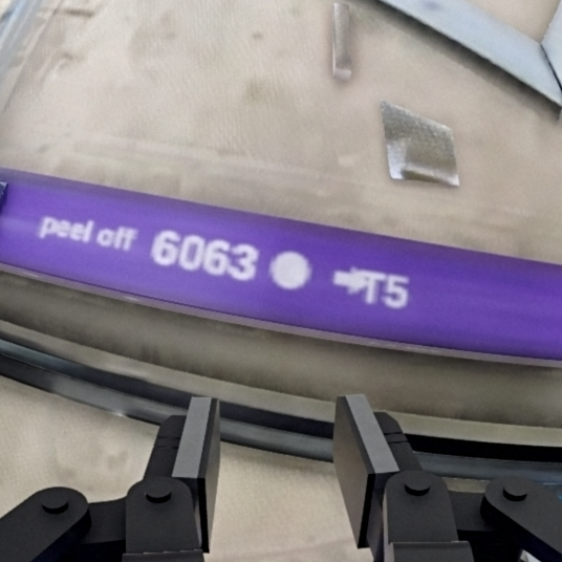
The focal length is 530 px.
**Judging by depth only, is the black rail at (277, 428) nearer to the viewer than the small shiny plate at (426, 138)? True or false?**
True.

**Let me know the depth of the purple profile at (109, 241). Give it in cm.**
23.9 centimetres.

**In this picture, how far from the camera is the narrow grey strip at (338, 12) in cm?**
30.1 centimetres.

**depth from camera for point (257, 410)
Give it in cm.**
25.4 centimetres.

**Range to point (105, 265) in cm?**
23.6 centimetres.

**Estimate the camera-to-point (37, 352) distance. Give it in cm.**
25.2 centimetres.

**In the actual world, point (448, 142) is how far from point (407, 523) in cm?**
25.5 centimetres.

